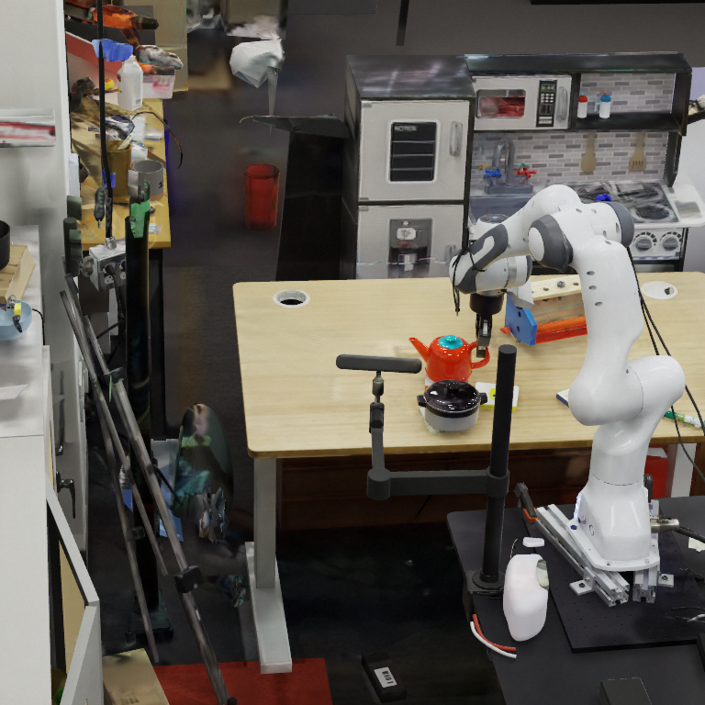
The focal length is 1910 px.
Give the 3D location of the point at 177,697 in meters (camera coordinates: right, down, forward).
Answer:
(-0.428, 0.844, 4.678)

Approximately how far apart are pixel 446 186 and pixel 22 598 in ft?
6.65

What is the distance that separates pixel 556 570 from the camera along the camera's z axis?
393.3 centimetres

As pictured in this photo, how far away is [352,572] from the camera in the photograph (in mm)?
5135

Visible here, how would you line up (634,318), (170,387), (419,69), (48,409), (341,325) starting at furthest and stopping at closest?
(170,387)
(419,69)
(341,325)
(48,409)
(634,318)

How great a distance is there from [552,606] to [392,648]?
1.09 m

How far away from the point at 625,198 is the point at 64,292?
160.6 cm

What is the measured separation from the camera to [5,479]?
11.825ft

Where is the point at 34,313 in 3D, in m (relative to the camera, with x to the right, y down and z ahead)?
(-0.691, -0.085, 4.150)

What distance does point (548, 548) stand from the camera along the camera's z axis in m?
4.00

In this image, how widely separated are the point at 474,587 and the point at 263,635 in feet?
3.56

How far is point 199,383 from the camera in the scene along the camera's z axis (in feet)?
19.50

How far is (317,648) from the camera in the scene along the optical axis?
485.7cm

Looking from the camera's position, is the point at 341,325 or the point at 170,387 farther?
the point at 170,387

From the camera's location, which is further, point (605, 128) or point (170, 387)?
point (170, 387)

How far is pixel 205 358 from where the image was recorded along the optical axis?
6073 mm

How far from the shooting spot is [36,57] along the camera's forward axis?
4315 millimetres
